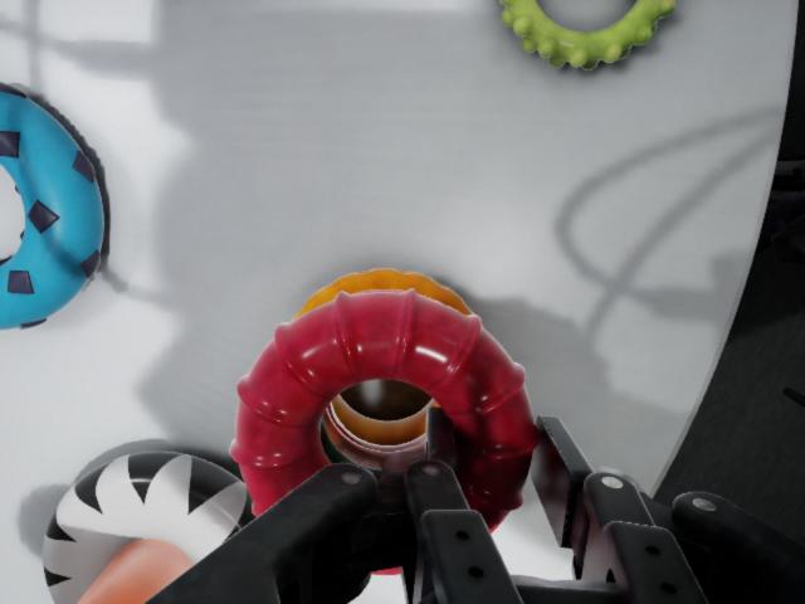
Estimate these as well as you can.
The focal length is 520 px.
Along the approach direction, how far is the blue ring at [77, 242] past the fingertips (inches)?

1.5

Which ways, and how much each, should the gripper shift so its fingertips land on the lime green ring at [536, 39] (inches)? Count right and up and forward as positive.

(0.8, 5.2, 1.9)

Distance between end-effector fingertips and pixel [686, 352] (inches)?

4.3

